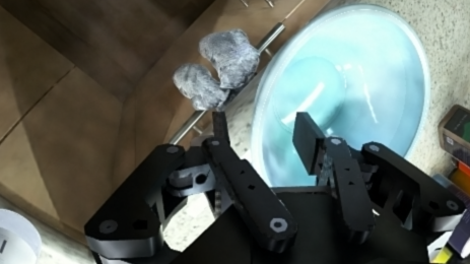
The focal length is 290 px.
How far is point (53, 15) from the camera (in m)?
0.874
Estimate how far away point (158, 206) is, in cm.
10.4
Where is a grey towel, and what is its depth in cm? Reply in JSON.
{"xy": [229, 52], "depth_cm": 32.9}
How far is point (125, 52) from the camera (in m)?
1.001
